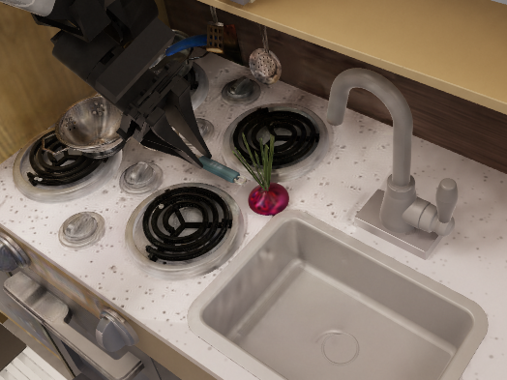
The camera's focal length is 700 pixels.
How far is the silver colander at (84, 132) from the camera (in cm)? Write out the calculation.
Actual size ~ 7.4 cm
Endpoints: (84, 98), (84, 155)
Size in the image = 155 - 98 = 57 px
Distance = focal length * actual size / size in the image = 700 * 7.4 / 57 = 90.9 cm
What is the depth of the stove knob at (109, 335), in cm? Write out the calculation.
Actual size ~ 3.5 cm
Endpoints: (100, 345), (121, 323)
Size in the image = sqrt((121 - 100)**2 + (345 - 323)**2) = 30 px
Distance = focal length * actual size / size in the image = 700 * 3.5 / 30 = 81.7 cm
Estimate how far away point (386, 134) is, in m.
0.879
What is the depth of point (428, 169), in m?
0.832
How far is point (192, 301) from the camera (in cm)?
72.6
